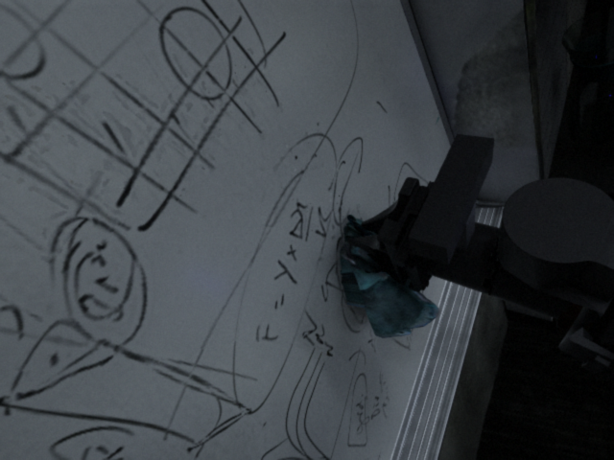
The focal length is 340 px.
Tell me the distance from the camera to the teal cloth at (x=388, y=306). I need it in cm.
36.1

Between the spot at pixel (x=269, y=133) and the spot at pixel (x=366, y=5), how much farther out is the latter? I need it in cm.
9.4

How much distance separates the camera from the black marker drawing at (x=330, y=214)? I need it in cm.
40.3

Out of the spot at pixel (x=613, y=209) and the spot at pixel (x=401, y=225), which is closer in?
spot at pixel (x=613, y=209)

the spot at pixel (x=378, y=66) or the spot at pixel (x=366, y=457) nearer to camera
spot at pixel (x=378, y=66)

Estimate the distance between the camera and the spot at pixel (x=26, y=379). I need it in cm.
20.1

